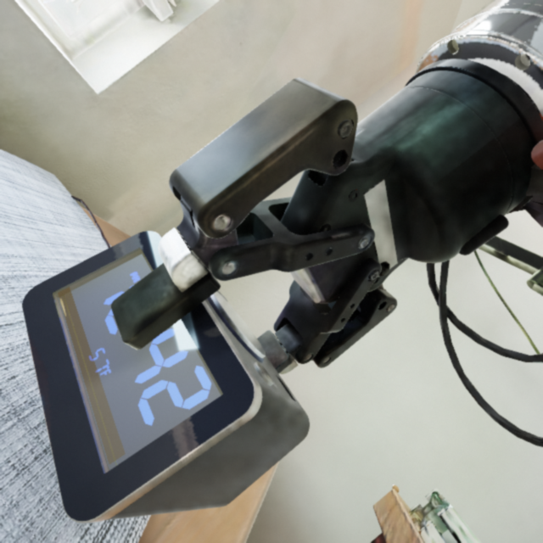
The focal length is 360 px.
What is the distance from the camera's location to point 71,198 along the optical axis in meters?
0.459

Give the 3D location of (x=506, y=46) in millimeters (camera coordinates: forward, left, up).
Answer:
(132, -86, 83)

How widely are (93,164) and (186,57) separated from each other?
20.7cm

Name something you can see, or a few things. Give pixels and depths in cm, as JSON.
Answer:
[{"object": "black box", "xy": [222, 386], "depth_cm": 11.3}]

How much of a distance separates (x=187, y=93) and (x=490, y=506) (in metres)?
0.921

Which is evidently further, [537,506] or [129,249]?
[537,506]

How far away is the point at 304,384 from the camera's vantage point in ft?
2.601

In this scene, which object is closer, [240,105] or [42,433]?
[42,433]

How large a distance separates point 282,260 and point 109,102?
47.1cm

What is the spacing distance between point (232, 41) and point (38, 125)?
292mm

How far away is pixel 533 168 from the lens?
5.46 inches

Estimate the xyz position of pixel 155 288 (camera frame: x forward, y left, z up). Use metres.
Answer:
(0.129, 0.041, -0.006)

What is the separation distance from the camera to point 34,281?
26.2cm

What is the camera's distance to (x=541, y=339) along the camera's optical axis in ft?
2.435

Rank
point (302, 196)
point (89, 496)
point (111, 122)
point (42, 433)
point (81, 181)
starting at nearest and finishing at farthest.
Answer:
point (89, 496)
point (302, 196)
point (42, 433)
point (111, 122)
point (81, 181)

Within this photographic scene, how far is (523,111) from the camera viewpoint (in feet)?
0.427

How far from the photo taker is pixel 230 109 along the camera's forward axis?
637mm

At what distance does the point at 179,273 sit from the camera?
117mm
